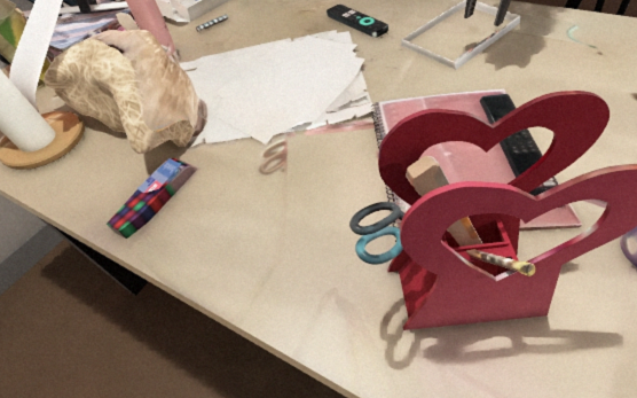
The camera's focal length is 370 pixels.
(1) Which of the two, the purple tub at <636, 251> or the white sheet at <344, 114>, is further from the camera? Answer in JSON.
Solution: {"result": "white sheet"}
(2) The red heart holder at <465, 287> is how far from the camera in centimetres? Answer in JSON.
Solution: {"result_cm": 32.8}
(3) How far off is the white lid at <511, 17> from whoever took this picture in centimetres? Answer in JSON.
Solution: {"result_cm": 78.1}
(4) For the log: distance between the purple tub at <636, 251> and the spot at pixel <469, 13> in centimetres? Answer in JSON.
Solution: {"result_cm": 44.8}
